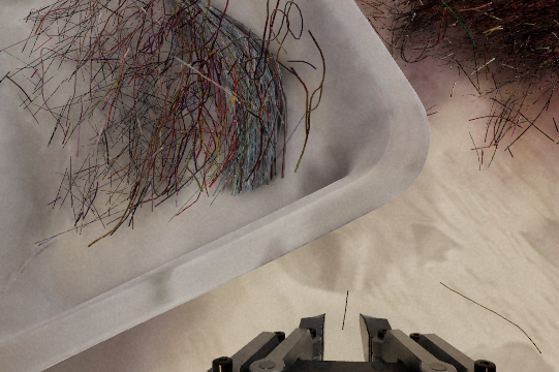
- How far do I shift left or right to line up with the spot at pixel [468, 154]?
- Right by 10 cm
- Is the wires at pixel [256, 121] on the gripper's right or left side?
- Left
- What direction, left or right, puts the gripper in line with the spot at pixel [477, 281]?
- Right
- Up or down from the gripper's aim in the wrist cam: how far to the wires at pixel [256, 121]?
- Up by 13 cm
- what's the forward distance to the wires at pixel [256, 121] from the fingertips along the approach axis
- 4 cm
